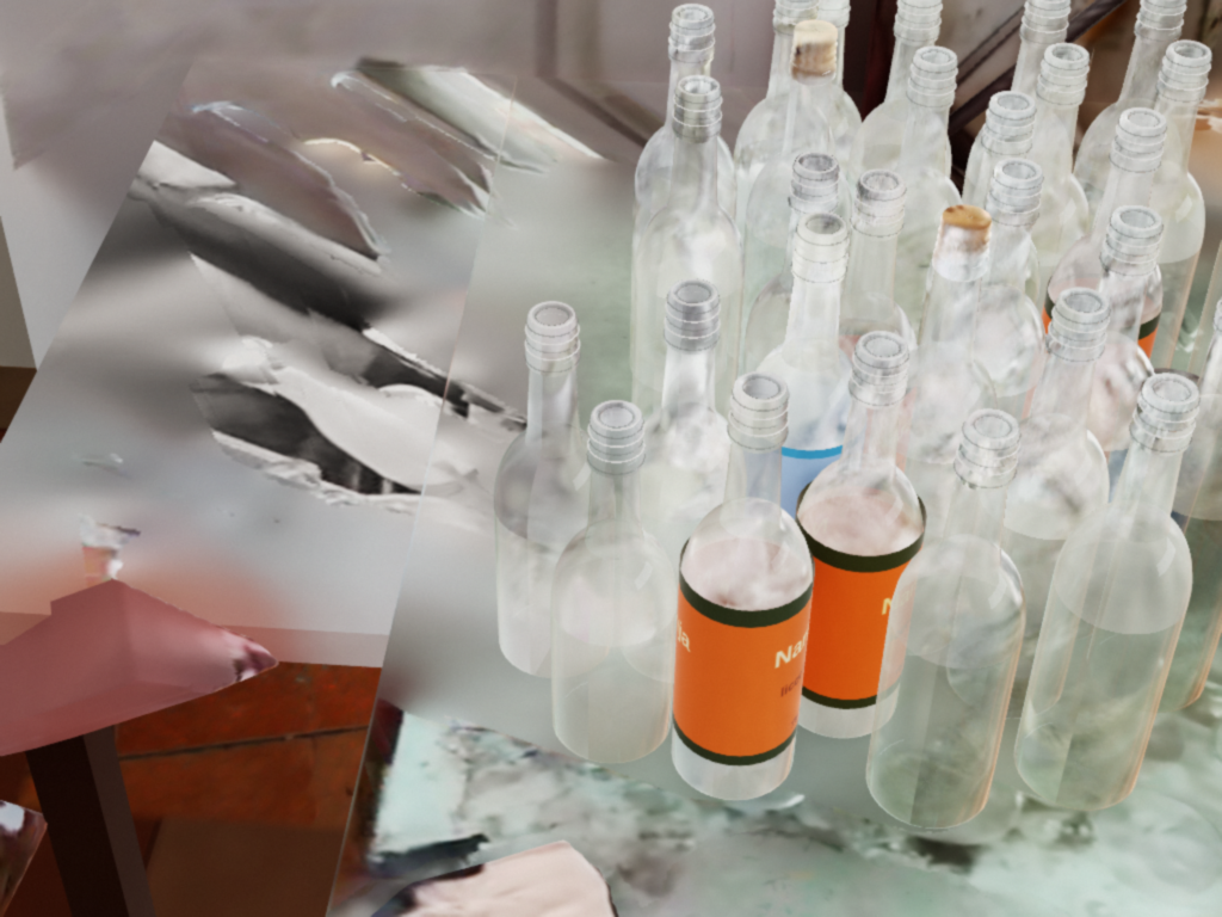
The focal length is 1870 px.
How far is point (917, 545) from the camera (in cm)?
101.5
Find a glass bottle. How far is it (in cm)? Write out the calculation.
Position in the image: (733, 742)
Opposite edges: (679, 582), (812, 588)
Apparent size = √((812 - 679)² + (588 - 582)²) = 133 px
True size ≈ 7.0 cm
Distance = focal length · true size / apparent size = 1870 · 7.0 / 133 = 98.4 cm
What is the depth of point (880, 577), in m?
1.012
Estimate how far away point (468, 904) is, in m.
1.008
